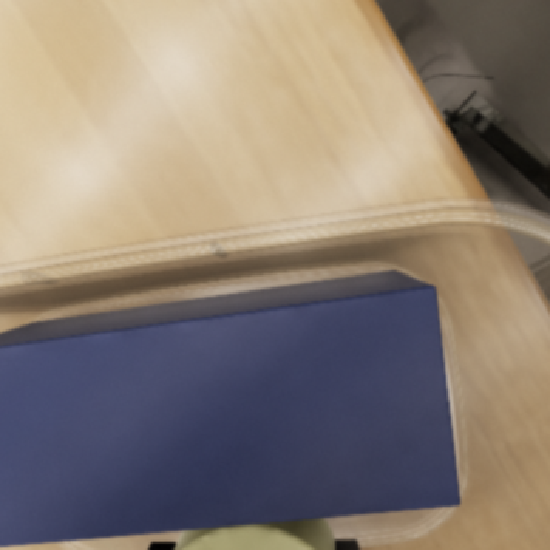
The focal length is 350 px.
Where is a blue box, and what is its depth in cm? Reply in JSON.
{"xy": [289, 411], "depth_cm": 8.3}
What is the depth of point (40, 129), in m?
0.12
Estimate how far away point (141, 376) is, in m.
0.09
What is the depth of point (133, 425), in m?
0.09
